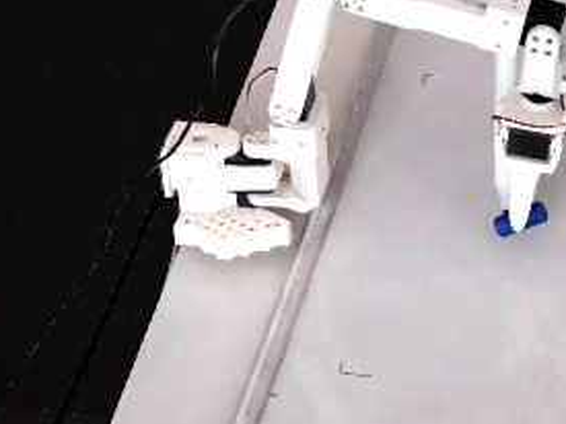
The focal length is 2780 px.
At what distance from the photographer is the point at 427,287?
2.040m

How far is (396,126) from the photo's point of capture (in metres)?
2.213

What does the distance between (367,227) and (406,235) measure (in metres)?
0.032

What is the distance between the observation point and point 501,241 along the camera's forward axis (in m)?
2.078

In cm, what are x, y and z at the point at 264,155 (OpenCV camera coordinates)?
(-1.4, -4.2, 208.0)

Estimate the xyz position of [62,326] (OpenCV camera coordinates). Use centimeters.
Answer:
(-25.7, 13.3, 326.0)

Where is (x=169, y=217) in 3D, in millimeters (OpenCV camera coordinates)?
(-139, 6, 3420)

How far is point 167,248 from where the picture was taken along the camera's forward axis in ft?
11.053

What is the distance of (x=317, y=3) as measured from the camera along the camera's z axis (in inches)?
77.62

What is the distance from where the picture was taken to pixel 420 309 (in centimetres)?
201.9

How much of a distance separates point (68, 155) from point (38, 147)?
4.7cm

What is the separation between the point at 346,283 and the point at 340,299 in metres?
0.020

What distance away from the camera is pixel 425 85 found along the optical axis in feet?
7.409

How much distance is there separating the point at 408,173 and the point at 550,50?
0.808ft

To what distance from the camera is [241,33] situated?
375.0 cm

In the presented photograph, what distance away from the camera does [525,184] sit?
2012mm
